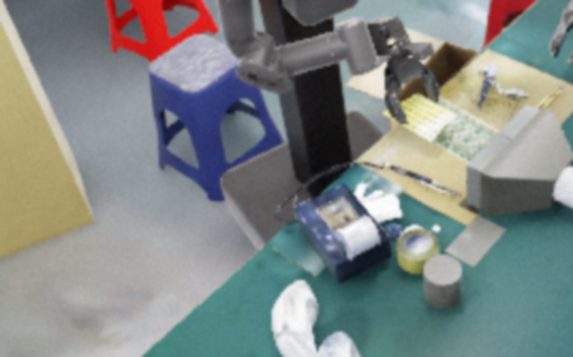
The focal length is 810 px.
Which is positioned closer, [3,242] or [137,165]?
[3,242]

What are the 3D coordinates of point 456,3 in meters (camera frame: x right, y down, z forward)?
(0.796, -0.821, 3.742)

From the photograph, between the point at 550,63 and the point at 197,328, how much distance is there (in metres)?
1.188

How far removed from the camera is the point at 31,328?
2.769m

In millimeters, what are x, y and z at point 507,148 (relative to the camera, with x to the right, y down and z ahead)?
(493, -67, 1784)

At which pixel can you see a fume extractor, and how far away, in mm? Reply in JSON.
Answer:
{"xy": [497, 176], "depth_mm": 1732}

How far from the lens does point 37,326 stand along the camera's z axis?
2772 millimetres

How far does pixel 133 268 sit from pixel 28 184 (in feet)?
1.528

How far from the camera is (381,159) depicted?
2005 mm

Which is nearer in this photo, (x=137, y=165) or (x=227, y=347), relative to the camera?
(x=227, y=347)

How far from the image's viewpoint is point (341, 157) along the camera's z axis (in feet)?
8.287

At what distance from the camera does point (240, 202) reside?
2.671m

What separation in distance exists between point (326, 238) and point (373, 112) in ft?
5.266

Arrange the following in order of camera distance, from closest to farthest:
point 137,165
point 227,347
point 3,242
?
1. point 227,347
2. point 3,242
3. point 137,165

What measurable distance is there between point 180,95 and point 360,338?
1.423m

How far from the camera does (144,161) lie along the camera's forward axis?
3.283 meters

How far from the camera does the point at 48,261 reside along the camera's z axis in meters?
2.973

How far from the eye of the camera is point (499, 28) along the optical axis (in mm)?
3147

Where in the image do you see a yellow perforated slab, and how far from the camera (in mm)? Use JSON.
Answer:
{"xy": [422, 118], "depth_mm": 1992}
